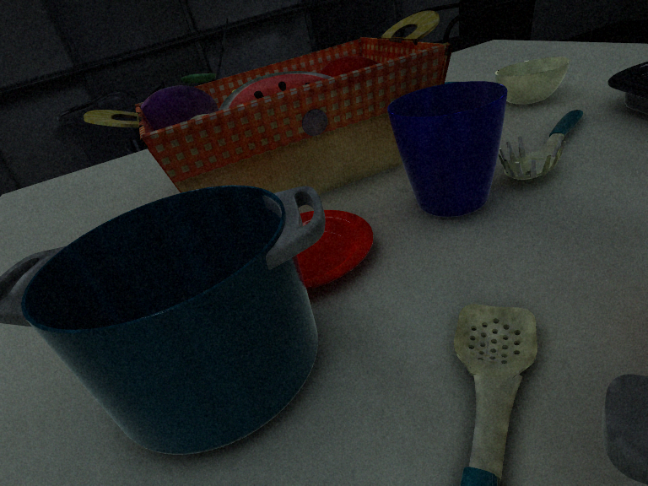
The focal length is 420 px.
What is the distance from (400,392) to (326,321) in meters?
0.065

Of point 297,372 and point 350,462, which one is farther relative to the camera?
point 297,372

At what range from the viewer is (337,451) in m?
0.174

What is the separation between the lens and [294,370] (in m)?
0.191

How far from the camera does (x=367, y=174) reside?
1.309 feet

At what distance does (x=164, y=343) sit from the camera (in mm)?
146

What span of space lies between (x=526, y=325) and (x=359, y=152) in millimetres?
226

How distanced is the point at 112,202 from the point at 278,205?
38.0 cm

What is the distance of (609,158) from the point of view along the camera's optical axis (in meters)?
0.331

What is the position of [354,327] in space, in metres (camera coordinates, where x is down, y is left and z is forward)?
(0.047, -0.017, 0.233)

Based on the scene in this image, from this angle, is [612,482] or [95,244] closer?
[612,482]

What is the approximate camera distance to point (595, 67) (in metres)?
0.535

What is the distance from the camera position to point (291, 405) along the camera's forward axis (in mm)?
198

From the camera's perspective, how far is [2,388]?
255mm

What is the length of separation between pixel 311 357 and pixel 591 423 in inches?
4.64

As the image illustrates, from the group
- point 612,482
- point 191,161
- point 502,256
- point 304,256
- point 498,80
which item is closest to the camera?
point 612,482

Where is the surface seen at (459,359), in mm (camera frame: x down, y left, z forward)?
(55, -64, 200)

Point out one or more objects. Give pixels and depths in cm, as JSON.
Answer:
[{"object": "blue cup", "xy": [461, 180], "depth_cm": 28.1}, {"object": "slotted utensil", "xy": [492, 377], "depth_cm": 17.8}, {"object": "teal pot", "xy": [217, 344], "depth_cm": 15.5}, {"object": "cream bowl", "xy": [518, 85], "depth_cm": 45.4}, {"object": "pasta server", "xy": [549, 148], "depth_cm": 34.9}]
